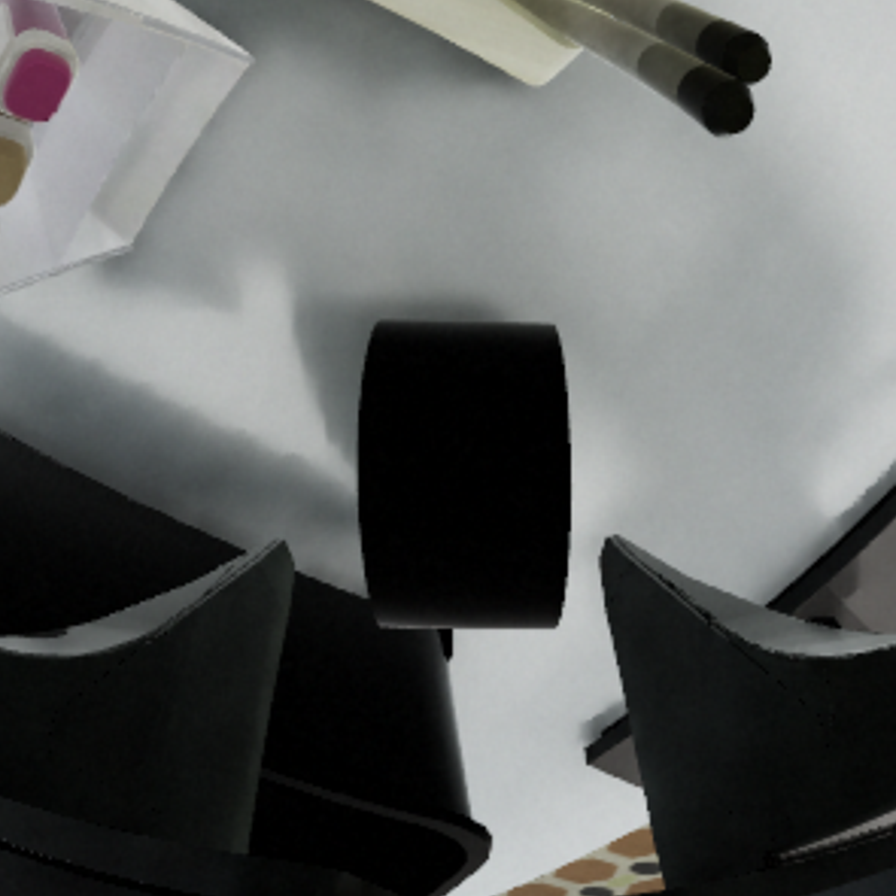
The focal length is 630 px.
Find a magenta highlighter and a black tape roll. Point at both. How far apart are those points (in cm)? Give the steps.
Magenta highlighter: pixel (34, 59), depth ≈ 6.9 cm
Black tape roll: pixel (496, 508), depth ≈ 14.0 cm
Gap in the image plane ≈ 10.5 cm
Depth gap = 14.0 - 6.9 = 7.1 cm
Straight-line distance = sqrt(gap in the image plane^2 + depth gap^2) = sqrt(10.5^2 + 7.1^2) = 12.7 cm
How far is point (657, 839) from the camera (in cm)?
9.9
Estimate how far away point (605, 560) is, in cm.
14.2
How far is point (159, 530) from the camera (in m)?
0.213
